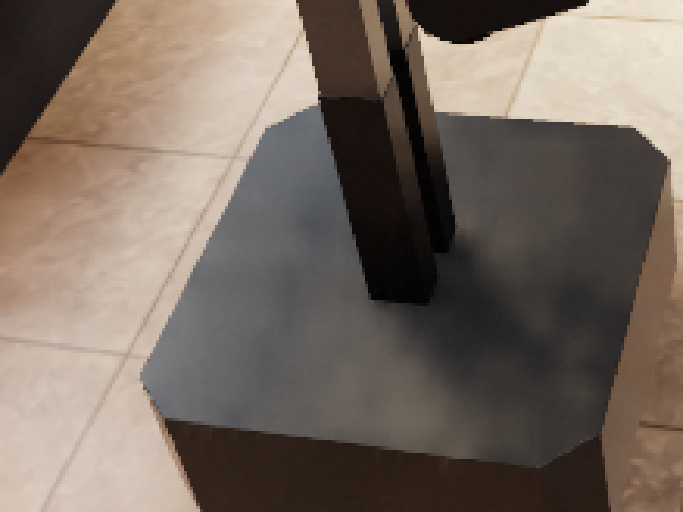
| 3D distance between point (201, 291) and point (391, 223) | 0.3 m |
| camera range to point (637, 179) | 2.2 m |
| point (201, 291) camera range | 2.2 m |
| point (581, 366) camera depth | 2.0 m |
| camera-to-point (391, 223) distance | 2.0 m |
